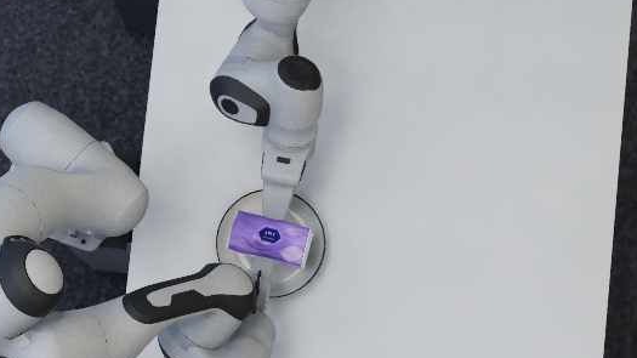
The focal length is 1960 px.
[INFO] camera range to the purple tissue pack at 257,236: 3.2 meters
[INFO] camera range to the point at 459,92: 3.3 meters
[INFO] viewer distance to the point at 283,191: 3.1 meters
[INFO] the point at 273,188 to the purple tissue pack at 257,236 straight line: 0.1 meters
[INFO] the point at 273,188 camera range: 3.1 meters
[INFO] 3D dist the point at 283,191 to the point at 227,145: 0.2 meters
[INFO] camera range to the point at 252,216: 3.2 meters
